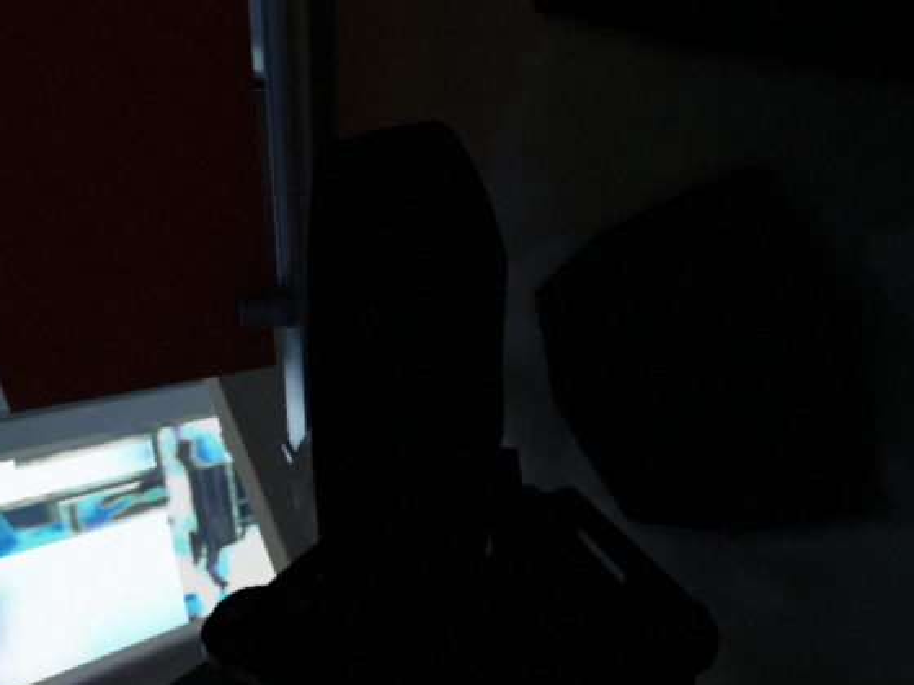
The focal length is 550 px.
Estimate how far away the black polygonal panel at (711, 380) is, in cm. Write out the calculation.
Physical span ≈ 17.4 cm
Edges: (636, 215), (778, 528)
Span in the image = √((778 - 636)² + (528 - 215)²) = 344 px
Distance = focal length · physical span / span in the image = 550 · 17.4 / 344 = 27.8 cm
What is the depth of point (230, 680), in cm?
101.3
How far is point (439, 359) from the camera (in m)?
0.14
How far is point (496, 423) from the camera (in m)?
0.15
